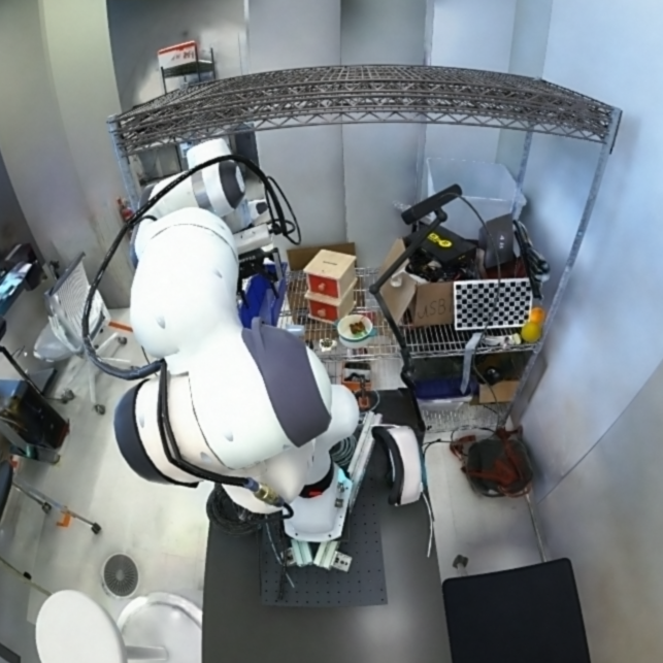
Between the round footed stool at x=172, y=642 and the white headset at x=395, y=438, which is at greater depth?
The round footed stool.
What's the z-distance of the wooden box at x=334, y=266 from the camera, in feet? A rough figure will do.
Approx. 4 feet.
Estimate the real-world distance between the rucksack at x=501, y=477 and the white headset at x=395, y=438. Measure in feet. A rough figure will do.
Approx. 3 feet.
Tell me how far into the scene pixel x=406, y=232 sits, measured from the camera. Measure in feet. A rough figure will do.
Approx. 7 feet.
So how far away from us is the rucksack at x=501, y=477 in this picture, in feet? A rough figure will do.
Approx. 5 feet.
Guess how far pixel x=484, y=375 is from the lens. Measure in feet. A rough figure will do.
Approx. 5 feet.
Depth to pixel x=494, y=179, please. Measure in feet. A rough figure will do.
Approx. 6 feet.
